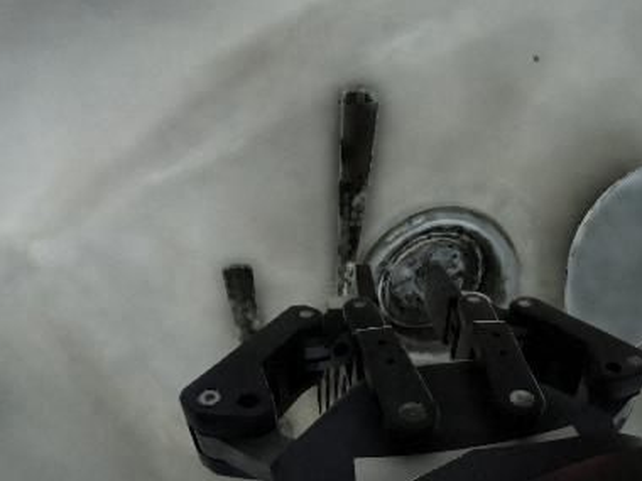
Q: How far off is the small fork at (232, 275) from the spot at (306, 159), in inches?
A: about 3.3 inches
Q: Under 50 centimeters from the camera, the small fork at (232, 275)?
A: yes
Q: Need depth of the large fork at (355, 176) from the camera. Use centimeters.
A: about 19.5 centimeters
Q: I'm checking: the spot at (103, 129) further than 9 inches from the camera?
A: no
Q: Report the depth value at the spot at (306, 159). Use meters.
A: about 0.202 meters
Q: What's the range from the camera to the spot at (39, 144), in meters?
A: about 0.120 meters
